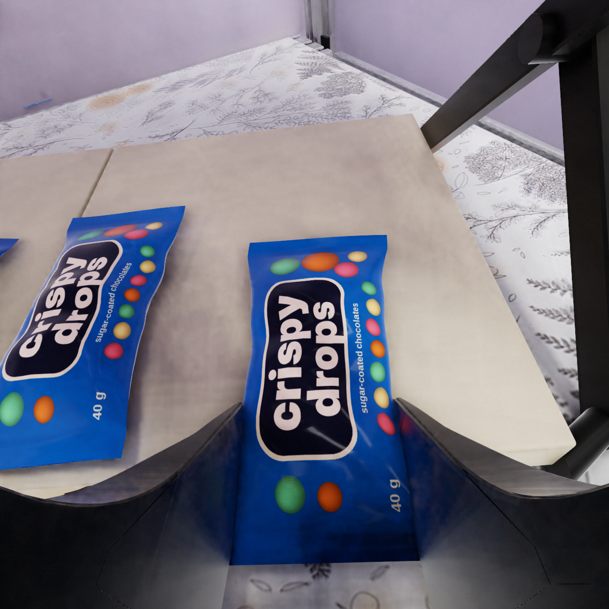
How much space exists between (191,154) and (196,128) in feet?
0.38

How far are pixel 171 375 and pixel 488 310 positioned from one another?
143 millimetres

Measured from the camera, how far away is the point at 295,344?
14.6 centimetres

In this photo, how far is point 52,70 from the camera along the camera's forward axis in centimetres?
45.0

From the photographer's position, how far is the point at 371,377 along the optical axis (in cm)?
14.1

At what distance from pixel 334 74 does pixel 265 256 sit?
34.8 cm

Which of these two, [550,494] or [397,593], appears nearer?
[550,494]

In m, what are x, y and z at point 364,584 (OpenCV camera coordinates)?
(0.021, 0.100, 0.142)

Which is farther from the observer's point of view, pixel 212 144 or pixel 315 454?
pixel 212 144

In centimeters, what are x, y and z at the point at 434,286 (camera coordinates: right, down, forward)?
(6.2, -0.9, 19.0)

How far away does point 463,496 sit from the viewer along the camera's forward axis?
0.08 metres

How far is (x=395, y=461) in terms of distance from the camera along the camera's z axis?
0.13 meters

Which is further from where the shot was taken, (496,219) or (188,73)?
(188,73)

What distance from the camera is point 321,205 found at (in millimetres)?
238

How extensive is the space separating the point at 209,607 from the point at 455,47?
50.2 cm

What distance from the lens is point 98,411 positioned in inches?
5.69

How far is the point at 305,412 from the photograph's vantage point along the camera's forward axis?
0.13 meters
